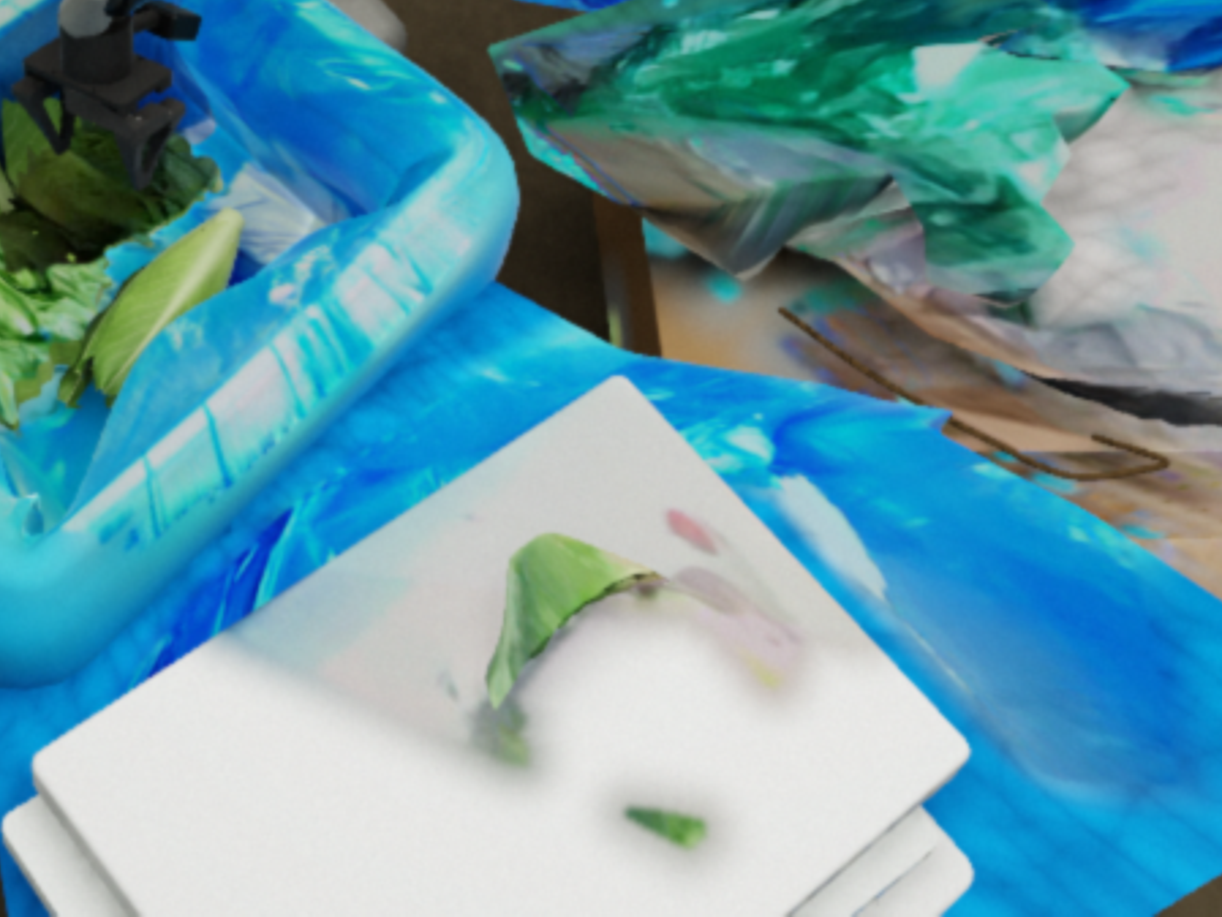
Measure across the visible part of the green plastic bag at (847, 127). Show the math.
Actual size: about 60.3 cm
Edges: (504, 91), (1068, 151)
Apparent size = sqrt((1068 - 504)^2 + (151 - 91)^2) = 567 px
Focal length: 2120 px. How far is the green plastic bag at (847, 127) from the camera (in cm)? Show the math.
Distance from the camera = focal length * actual size / apparent size = 2120 * 60.3 / 567 = 225.5 cm
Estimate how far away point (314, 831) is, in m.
1.501
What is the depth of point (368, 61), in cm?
186.5
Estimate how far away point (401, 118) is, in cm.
184.0
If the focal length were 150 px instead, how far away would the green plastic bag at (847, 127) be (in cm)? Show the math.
Distance from the camera = focal length * actual size / apparent size = 150 * 60.3 / 567 = 16.0 cm
